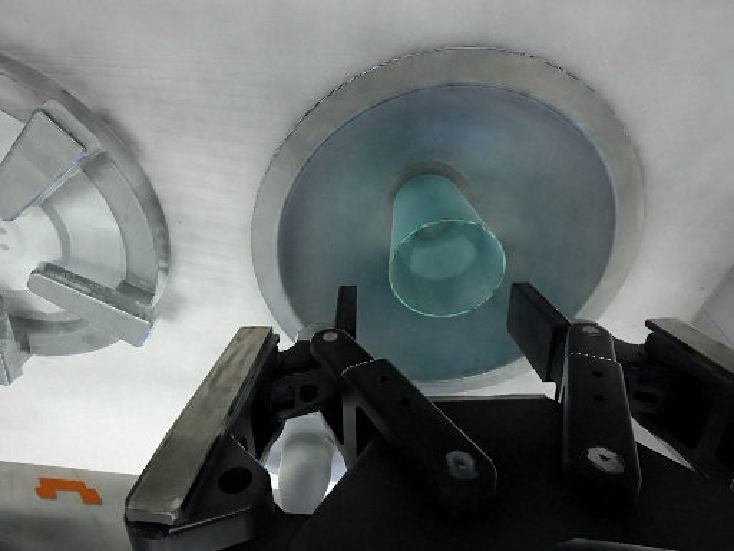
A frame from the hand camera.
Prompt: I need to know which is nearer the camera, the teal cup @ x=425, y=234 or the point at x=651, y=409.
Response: The point at x=651, y=409 is closest.

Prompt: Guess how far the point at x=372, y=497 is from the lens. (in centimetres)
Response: 7.5 centimetres.

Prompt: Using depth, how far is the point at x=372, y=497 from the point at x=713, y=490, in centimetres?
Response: Around 6.1 centimetres.

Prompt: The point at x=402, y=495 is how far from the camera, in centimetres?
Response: The point at x=402, y=495 sits about 7.5 centimetres away.

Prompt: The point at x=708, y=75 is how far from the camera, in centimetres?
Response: About 14.4 centimetres.

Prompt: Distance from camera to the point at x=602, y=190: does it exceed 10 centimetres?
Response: Yes

